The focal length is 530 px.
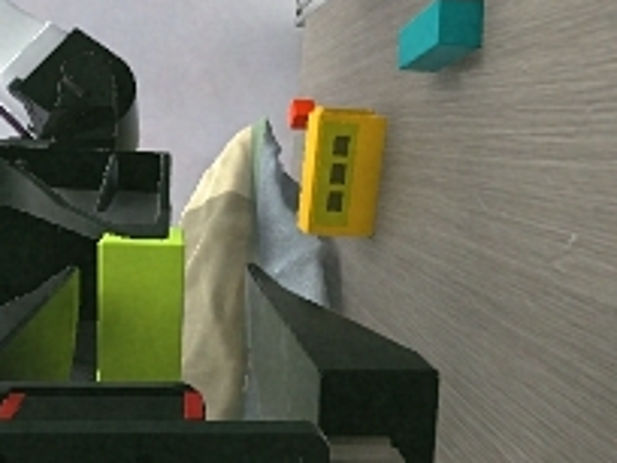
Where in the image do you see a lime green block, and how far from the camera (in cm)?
(137, 295), 14.3 cm

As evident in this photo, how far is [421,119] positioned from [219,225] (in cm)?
23.7

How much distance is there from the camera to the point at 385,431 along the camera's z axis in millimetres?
99

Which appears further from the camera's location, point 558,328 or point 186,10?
point 186,10

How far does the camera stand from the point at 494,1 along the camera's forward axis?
315 millimetres

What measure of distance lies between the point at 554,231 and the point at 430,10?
0.143m

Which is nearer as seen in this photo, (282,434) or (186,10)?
(282,434)

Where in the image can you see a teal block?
(427, 37)

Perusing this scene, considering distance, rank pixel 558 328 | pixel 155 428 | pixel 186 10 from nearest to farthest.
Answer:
pixel 155 428, pixel 558 328, pixel 186 10

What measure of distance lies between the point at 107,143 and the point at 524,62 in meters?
0.220

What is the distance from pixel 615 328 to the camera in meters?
0.233

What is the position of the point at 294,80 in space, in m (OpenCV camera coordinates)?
(-0.031, -0.216, 0.773)

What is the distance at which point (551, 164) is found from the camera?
0.268 metres

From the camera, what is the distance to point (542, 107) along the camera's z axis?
0.276 metres

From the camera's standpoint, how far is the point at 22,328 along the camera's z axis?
0.102 meters

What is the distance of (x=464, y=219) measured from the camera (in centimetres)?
33.3

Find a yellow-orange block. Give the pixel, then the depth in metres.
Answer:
[343,177], 0.438 metres

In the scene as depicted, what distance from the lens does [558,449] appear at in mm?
257

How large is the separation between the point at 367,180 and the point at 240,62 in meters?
0.390

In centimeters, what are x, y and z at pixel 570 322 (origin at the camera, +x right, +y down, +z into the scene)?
(10.1, 3.7, 25.4)
